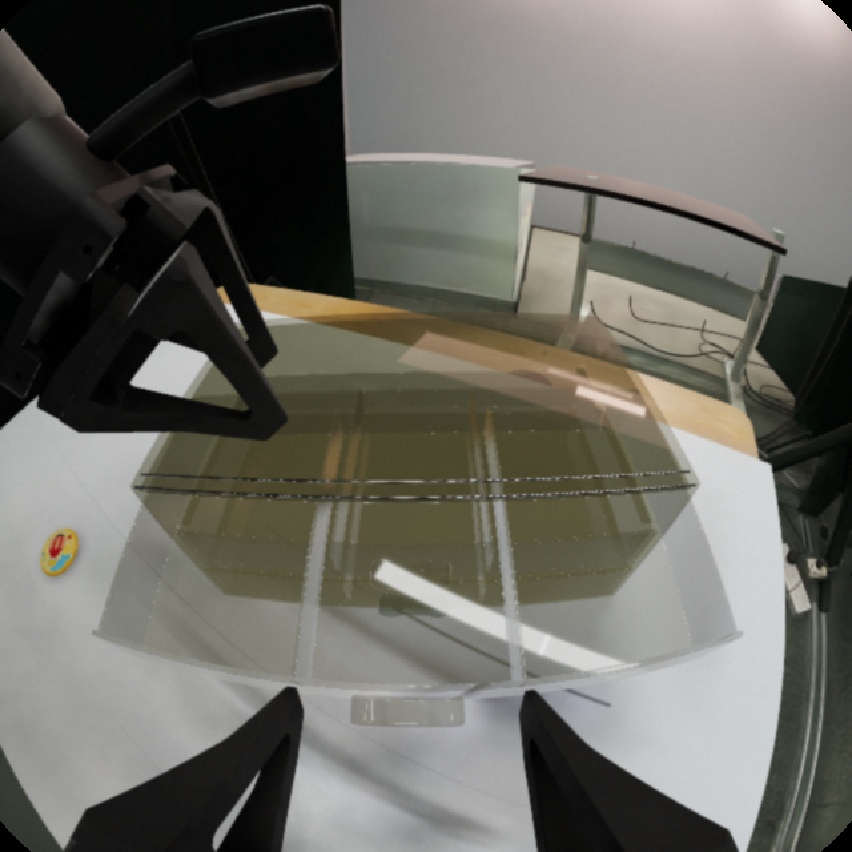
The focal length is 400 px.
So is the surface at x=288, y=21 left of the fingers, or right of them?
left
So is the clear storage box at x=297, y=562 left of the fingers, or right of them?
left
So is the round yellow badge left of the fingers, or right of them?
left
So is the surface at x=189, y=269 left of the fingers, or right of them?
left
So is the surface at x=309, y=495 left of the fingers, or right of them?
left
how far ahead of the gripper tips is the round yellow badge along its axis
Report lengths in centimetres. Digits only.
10.2
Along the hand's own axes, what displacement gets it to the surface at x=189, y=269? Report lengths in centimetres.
5.5 left, 12.4 up, 1.4 forward
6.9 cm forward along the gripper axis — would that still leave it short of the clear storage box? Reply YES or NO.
NO
